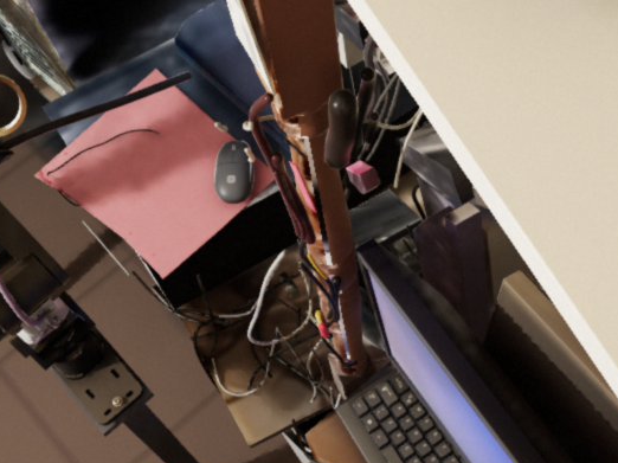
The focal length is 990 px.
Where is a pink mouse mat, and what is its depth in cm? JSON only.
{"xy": [172, 204], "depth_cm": 138.3}
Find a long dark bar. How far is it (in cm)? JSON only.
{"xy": [8, 143], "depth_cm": 127.4}
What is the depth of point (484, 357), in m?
0.952
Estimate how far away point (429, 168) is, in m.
1.081
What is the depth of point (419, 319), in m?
0.926
